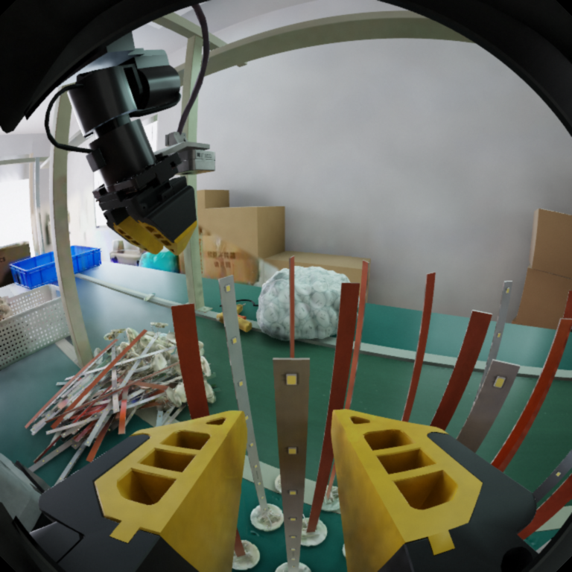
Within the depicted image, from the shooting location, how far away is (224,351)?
650mm

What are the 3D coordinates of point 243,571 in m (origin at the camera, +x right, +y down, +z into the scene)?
(-0.045, 0.302, 0.169)

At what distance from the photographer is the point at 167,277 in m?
1.28

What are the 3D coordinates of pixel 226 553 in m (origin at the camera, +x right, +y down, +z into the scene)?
(-0.017, 0.075, 0.048)

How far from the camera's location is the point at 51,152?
14.40 inches

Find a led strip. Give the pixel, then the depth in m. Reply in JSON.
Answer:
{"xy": [485, 412], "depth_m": 0.064}

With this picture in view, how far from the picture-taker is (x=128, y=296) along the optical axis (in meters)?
1.02

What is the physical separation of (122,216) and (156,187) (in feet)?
0.21

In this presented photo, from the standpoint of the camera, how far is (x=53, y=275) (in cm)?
122.8

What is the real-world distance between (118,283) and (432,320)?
1.38 meters

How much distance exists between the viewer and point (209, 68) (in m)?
0.81

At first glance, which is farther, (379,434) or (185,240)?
(185,240)

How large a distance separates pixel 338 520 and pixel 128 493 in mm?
324

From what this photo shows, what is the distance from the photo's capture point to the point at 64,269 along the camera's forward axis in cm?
43.6

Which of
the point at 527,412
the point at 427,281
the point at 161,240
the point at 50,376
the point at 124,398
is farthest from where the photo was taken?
the point at 50,376

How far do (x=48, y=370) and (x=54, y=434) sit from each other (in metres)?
0.25

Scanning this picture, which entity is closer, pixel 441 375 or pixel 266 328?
pixel 441 375

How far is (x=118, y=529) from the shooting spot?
0.02 meters
